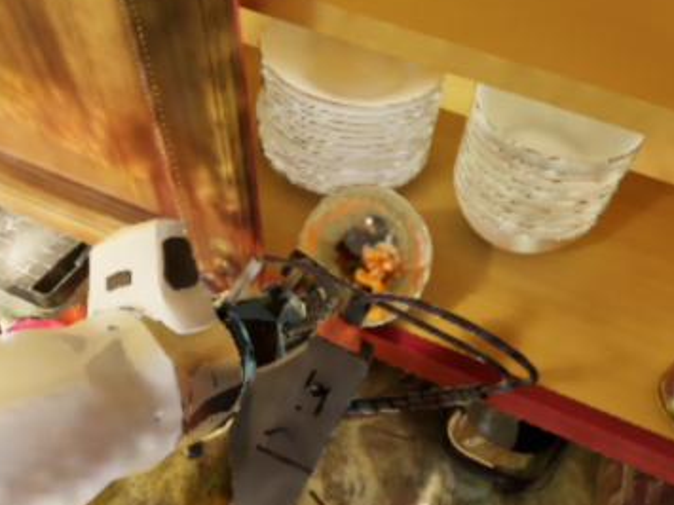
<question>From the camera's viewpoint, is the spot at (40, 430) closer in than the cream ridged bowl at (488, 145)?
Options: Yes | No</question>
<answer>Yes</answer>
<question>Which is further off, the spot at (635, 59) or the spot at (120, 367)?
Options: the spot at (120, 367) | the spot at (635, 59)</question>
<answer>the spot at (635, 59)</answer>
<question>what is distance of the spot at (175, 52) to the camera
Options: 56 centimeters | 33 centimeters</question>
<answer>33 centimeters</answer>
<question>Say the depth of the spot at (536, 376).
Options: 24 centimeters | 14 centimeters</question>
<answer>24 centimeters</answer>
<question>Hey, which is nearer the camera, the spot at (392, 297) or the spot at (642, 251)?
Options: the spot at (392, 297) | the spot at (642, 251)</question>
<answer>the spot at (392, 297)</answer>
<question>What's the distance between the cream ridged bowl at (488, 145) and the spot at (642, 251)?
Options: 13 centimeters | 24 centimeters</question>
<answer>24 centimeters</answer>
